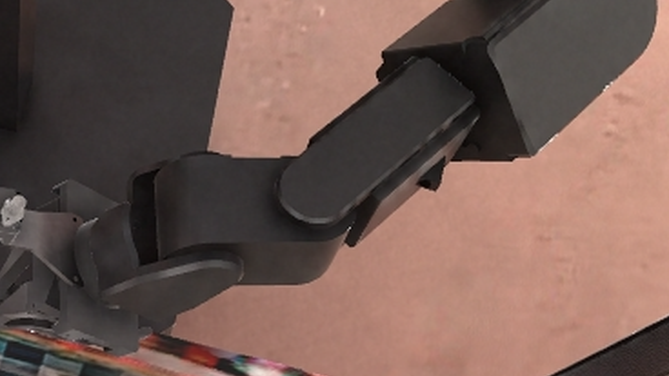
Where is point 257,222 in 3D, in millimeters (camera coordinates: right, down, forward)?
(-43, 19, 554)

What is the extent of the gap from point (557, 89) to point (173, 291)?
0.270 m

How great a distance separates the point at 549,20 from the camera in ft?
2.084

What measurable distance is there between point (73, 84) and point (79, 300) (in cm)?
69.2

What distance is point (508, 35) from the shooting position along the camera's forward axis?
2.005 feet

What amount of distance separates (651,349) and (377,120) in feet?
0.733

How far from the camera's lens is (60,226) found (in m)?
0.581

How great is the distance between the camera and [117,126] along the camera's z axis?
120.2 cm

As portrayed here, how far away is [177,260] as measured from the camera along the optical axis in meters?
0.548

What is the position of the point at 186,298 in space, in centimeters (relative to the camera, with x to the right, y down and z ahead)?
(-8.7, 6.5, 57.8)

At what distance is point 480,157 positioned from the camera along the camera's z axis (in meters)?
0.662

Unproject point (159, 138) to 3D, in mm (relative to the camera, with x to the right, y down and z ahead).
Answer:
(-216, -61, 1210)

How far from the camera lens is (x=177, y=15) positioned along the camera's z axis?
1.322 m

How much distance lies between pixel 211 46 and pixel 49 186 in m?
0.308

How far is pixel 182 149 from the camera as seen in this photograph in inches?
47.70

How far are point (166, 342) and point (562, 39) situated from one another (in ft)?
1.165

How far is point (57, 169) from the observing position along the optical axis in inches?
45.13
